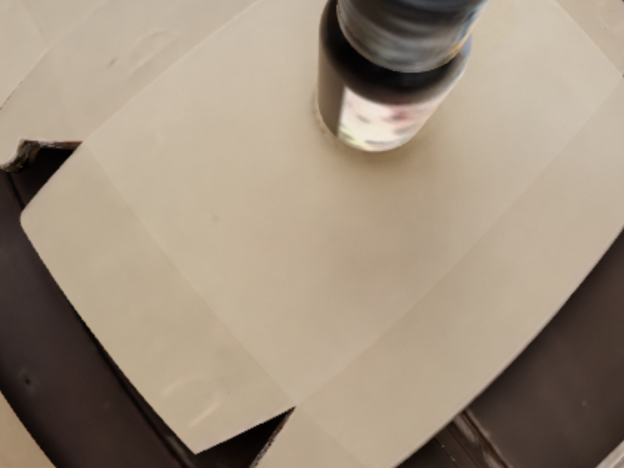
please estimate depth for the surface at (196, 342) about 14.9cm
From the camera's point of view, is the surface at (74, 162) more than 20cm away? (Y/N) N
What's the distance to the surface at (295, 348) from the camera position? about 15.1cm
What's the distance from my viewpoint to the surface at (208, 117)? about 15.7cm
